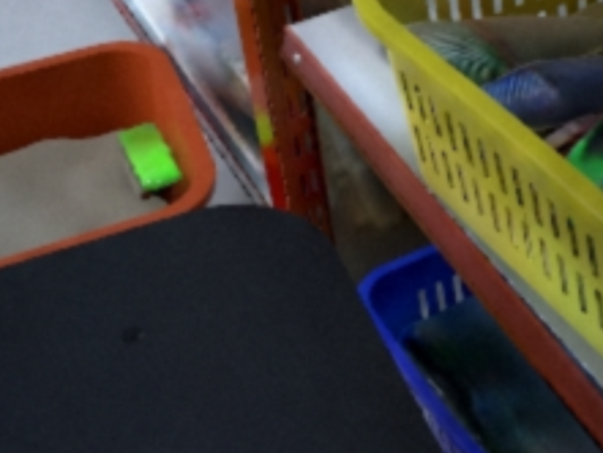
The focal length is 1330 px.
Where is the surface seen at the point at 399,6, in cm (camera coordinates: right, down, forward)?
(5.9, -13.3, 79.9)

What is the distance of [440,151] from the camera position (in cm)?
76.2

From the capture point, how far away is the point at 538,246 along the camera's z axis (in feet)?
2.286

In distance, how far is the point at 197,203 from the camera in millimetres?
1225

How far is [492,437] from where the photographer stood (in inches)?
37.49

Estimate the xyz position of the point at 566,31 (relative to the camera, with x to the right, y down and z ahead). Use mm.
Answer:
(161, -119, 794)

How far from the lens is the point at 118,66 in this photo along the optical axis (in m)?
1.456

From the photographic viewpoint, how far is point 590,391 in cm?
67.7

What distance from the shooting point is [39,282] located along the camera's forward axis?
2.843ft

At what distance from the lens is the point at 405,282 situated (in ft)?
3.459

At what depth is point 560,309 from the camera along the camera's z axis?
2.337 ft

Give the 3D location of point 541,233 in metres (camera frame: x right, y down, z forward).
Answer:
(0.125, 0.004, 0.683)

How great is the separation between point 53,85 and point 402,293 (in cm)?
56.4
